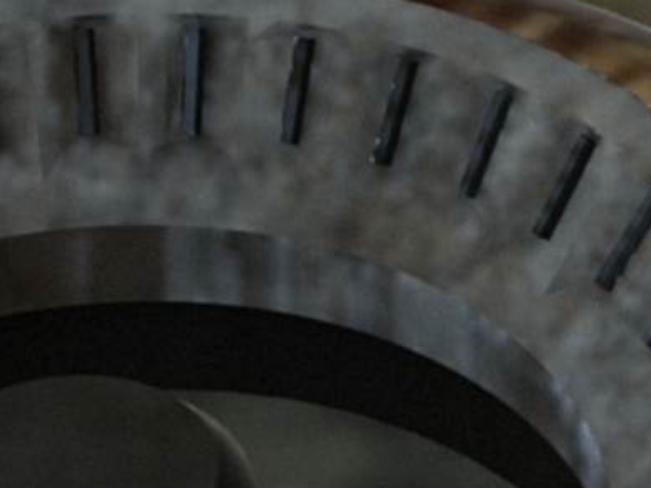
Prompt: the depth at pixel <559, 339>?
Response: About 21.3 inches.

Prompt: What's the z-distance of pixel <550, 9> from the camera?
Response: About 21.9 inches.

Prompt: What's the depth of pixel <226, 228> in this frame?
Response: About 22.0 inches.

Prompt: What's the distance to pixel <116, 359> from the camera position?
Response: About 22.4 inches.

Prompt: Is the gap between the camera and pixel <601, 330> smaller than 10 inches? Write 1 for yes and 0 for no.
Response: 0

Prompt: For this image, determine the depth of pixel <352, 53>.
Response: About 21.9 inches.

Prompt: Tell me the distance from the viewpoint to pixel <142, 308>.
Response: About 22.3 inches.

